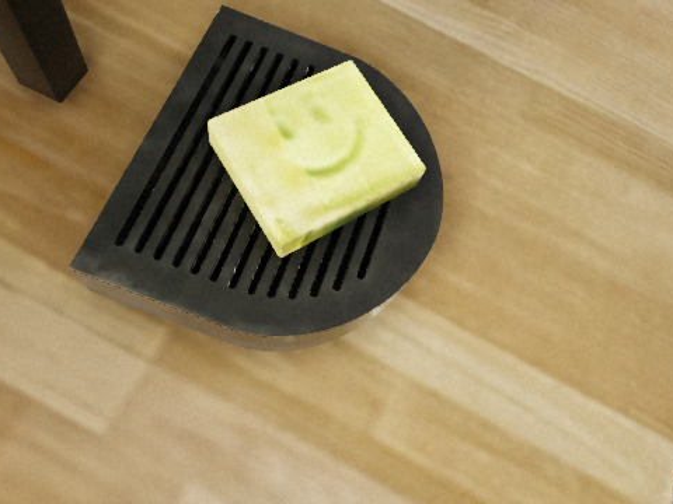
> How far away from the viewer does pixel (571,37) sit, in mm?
290
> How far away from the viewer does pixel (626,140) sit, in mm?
271
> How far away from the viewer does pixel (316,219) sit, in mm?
183
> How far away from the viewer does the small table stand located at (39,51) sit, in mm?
204
